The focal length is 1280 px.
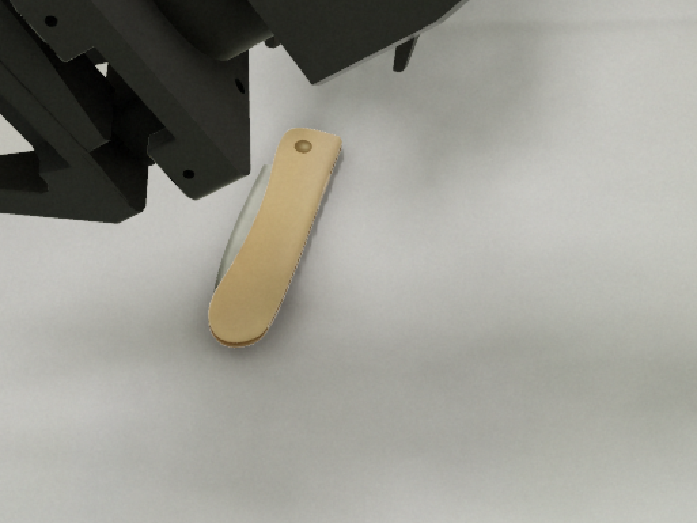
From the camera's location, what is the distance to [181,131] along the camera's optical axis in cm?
25.9

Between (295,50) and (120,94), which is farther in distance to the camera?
(120,94)

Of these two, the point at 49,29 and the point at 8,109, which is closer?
the point at 49,29

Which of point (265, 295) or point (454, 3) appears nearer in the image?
point (454, 3)

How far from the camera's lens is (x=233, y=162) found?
267 millimetres

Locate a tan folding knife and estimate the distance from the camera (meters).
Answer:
(265, 265), 0.441 meters

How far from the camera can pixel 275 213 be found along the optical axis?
0.456m

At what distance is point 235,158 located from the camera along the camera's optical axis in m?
0.269

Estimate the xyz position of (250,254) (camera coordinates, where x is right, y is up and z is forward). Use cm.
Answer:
(-3.4, 0.2, 44.4)

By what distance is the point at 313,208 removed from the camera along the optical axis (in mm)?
459

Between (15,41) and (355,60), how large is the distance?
69 mm

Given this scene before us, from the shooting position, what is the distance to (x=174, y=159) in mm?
264

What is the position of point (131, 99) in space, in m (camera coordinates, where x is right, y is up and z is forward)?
(-0.048, 0.036, 0.282)

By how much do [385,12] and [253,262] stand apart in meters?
0.195

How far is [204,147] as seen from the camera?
0.860 feet

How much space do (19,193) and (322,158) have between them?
199 millimetres

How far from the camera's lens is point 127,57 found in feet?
0.805
